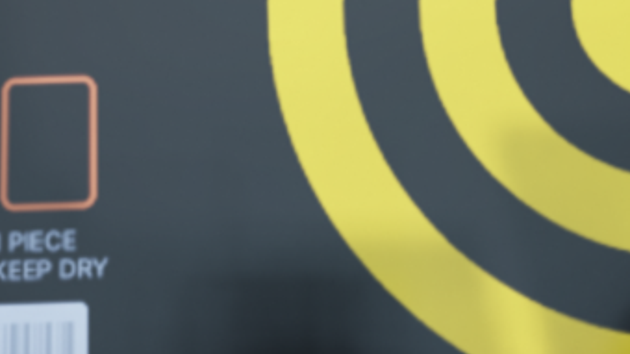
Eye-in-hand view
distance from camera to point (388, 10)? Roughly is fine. 13cm
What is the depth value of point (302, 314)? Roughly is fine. 13cm
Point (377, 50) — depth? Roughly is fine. 13cm
